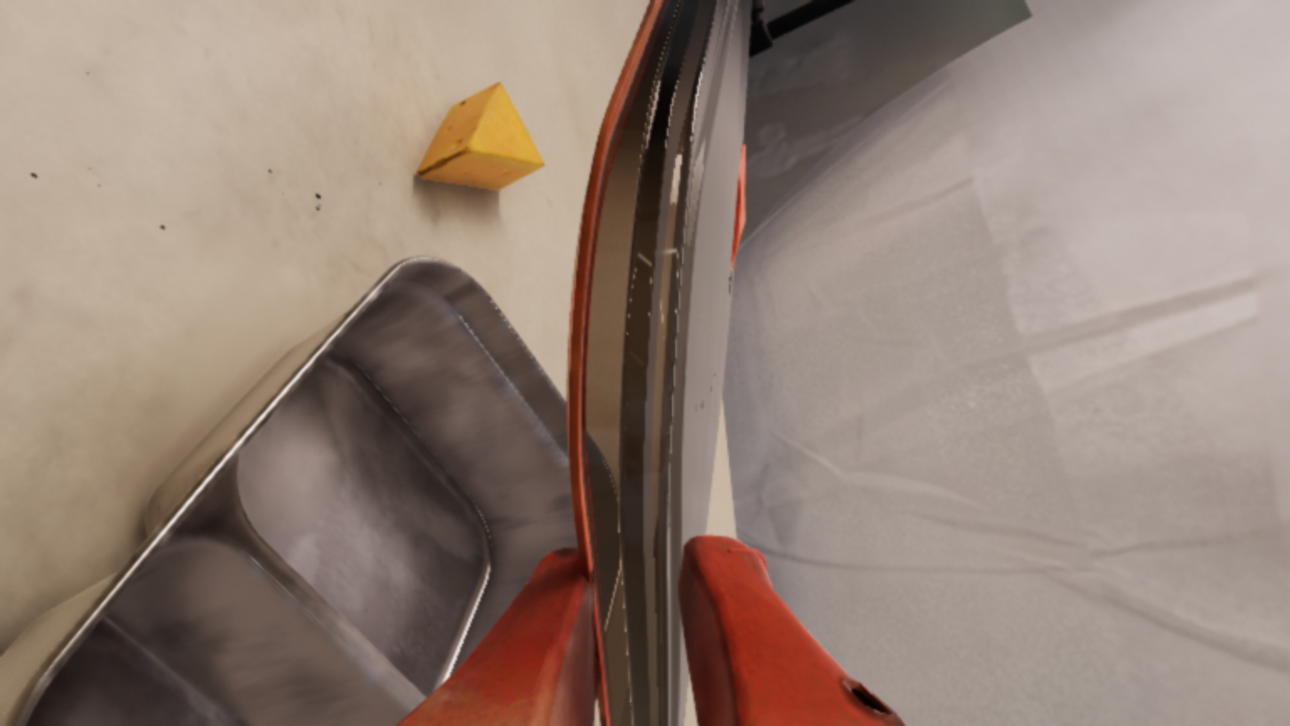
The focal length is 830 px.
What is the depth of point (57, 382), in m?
0.23
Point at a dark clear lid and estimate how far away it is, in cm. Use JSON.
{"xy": [629, 491], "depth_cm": 8.8}
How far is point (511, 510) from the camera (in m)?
0.36
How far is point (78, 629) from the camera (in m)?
0.15
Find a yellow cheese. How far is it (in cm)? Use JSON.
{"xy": [487, 160], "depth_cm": 40.8}
